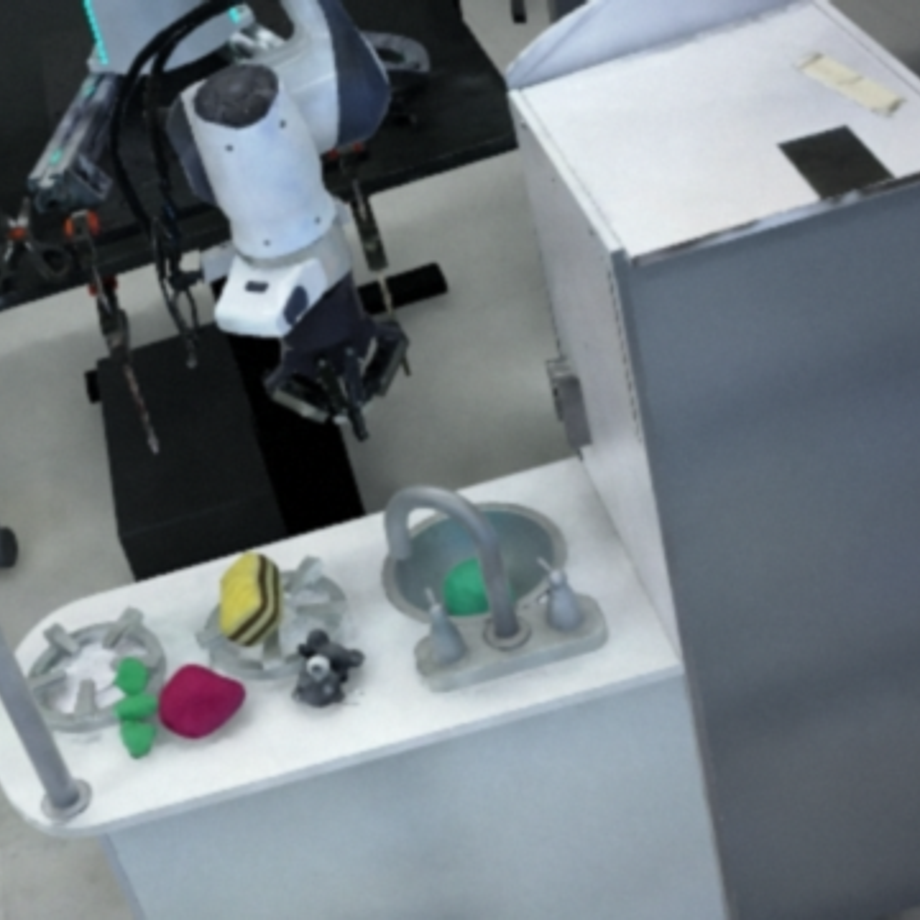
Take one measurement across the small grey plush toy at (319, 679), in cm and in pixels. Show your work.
Real size ≈ 5.7 cm
Edges: (310, 705), (334, 643)
Apparent size = sqrt((334 - 310)^2 + (705 - 643)^2) = 66 px
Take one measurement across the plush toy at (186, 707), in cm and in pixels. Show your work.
Real size ≈ 11.1 cm
Edges: (113, 707), (240, 707)
Apparent size = 240 - 113 = 127 px
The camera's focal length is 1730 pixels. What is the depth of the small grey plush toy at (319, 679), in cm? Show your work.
Distance = focal length * real size / apparent size = 1730 * 5.7 / 66 = 149.4 cm
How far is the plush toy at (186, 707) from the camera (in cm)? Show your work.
Distance = focal length * real size / apparent size = 1730 * 11.1 / 127 = 151.2 cm
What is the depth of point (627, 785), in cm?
145.2
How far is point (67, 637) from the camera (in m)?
1.577
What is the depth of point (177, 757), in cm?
144.8
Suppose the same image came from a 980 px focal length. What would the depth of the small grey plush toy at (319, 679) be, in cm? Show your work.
Distance = focal length * real size / apparent size = 980 * 5.7 / 66 = 84.6 cm
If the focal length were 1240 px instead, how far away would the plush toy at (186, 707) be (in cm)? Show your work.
Distance = focal length * real size / apparent size = 1240 * 11.1 / 127 = 108.4 cm
